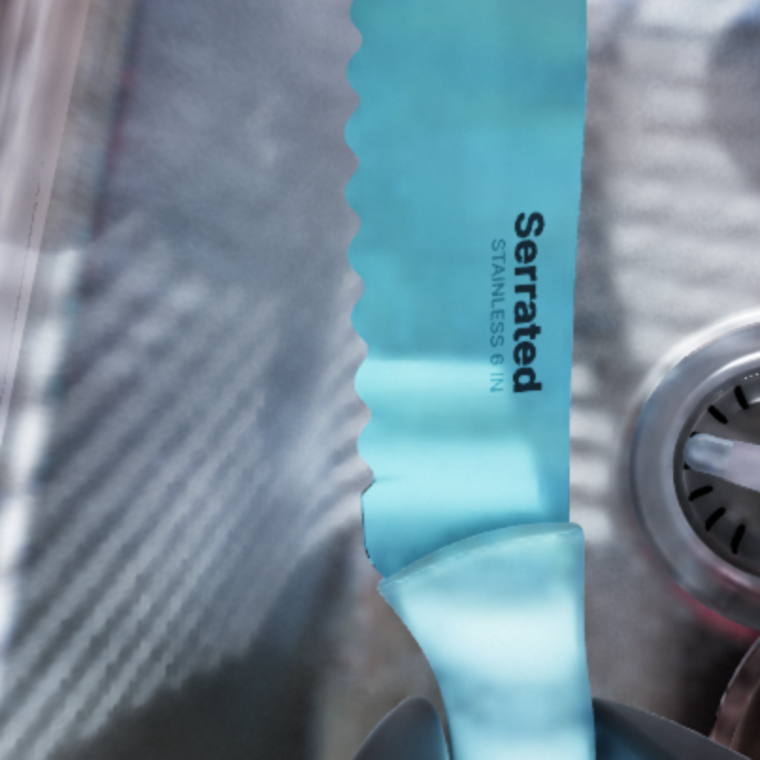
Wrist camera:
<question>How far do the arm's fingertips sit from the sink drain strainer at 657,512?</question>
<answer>Around 18.8 centimeters to the sink drain strainer at 657,512.</answer>
